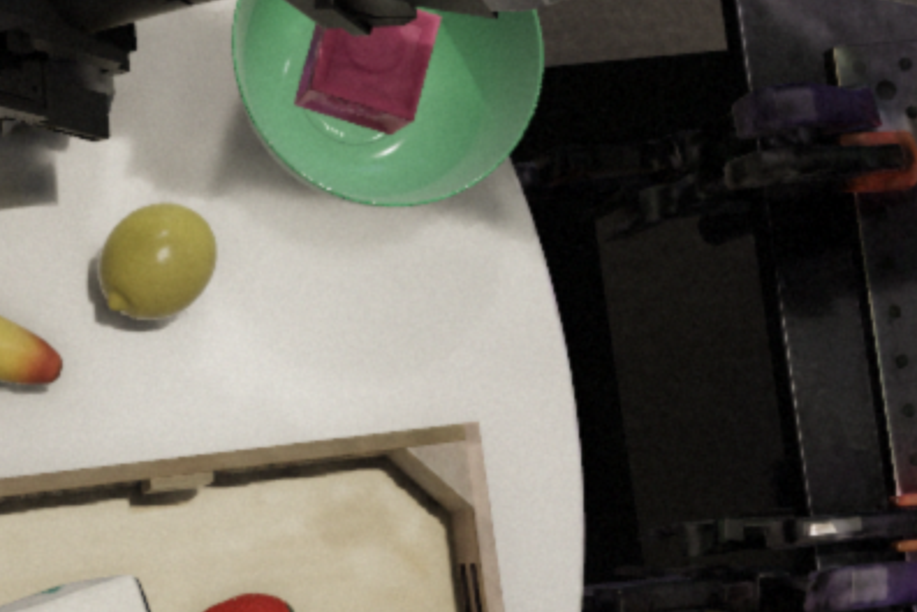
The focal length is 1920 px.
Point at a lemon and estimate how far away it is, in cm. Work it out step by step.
Location: (151, 270)
Endpoints: (157, 201), (157, 319)
Size in the image = 319 - 201 = 118 px
True size ≈ 5.7 cm
Depth = focal length · true size / size in the image = 1920 · 5.7 / 118 = 92.7 cm
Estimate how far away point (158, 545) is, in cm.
95.1
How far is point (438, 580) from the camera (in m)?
0.97
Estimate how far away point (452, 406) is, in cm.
98.5
